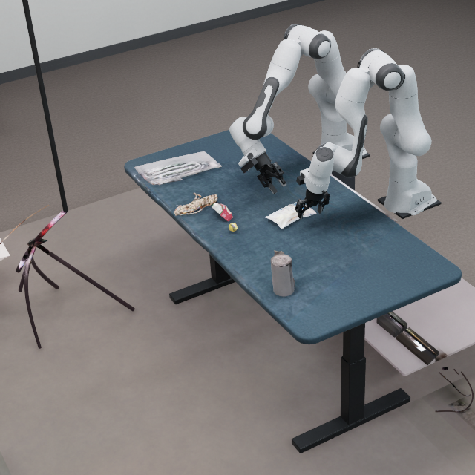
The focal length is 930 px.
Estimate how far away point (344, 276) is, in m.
3.503
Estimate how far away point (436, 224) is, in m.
5.083
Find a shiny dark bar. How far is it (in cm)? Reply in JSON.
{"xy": [428, 351], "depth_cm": 393.7}
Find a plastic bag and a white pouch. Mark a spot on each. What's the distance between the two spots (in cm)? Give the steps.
Plastic bag: pixel (166, 175), depth: about 417.3 cm
White pouch: pixel (283, 220), depth: about 378.3 cm
Offset across the image: about 55.0 cm
Depth offset = 417.3 - 378.3 = 39.0 cm
Total distance = sqrt(offset across the image^2 + depth offset^2) = sqrt(55.0^2 + 39.0^2) = 67.4 cm
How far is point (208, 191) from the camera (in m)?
4.074
